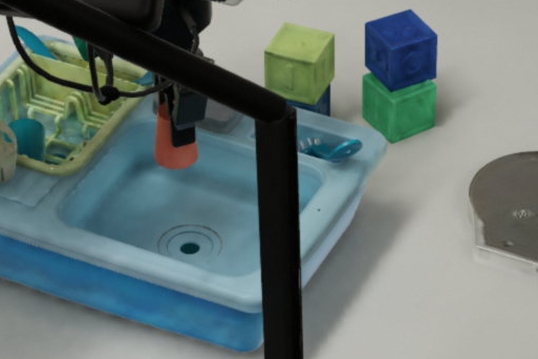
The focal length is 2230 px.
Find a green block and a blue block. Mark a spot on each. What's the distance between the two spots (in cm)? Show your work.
Green block: at (418, 101), depth ≈ 220.9 cm
Blue block: at (396, 64), depth ≈ 219.0 cm
Offset across the image ≈ 4.3 cm
Depth offset = 220.9 - 219.0 = 1.9 cm
Straight-line distance = √(offset across the image² + depth offset²) = √(4.3² + 1.9²) = 4.7 cm
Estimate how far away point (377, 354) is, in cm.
197.2
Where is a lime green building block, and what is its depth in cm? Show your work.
Position in the image: (285, 74)
Edge pixels: (291, 99), (307, 27)
Size in pixels = √((307 - 291)² + (99 - 27)²) = 74 px
True size ≈ 7.4 cm
Distance from the camera = focal length · true size / size in pixels = 2230 · 7.4 / 74 = 223.0 cm
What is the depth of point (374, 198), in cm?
214.9
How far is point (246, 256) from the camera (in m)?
2.02
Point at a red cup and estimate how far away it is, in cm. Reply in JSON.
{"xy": [163, 124], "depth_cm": 200.9}
